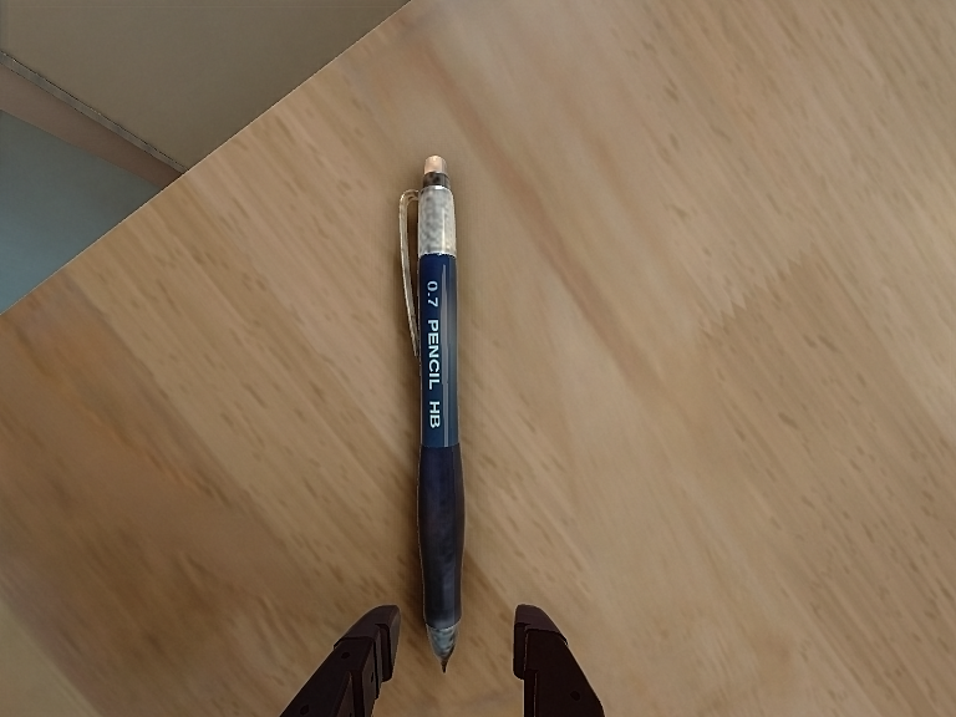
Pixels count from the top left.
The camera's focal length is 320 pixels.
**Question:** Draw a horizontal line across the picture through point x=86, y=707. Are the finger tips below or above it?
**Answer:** Above

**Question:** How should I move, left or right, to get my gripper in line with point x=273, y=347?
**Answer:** Left

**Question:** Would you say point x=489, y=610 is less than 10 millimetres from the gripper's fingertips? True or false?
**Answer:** False

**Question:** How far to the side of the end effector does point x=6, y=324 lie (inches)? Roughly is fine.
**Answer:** Left: 5 inches

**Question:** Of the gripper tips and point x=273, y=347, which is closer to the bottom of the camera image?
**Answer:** The gripper tips

